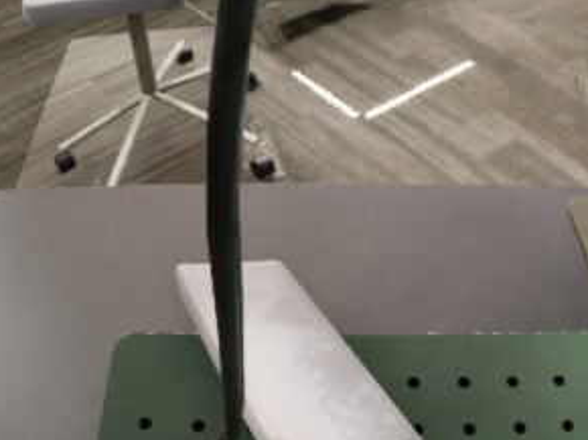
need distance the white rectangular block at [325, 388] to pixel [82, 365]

13.7 cm

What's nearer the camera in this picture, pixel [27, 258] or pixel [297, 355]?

pixel [297, 355]

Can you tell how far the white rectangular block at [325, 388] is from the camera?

27.5 cm

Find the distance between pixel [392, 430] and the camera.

26.1 cm

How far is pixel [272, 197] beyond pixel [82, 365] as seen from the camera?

8.2 cm

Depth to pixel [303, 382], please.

27.7 cm

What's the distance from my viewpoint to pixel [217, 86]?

8.9 cm

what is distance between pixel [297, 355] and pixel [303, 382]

1.4 cm

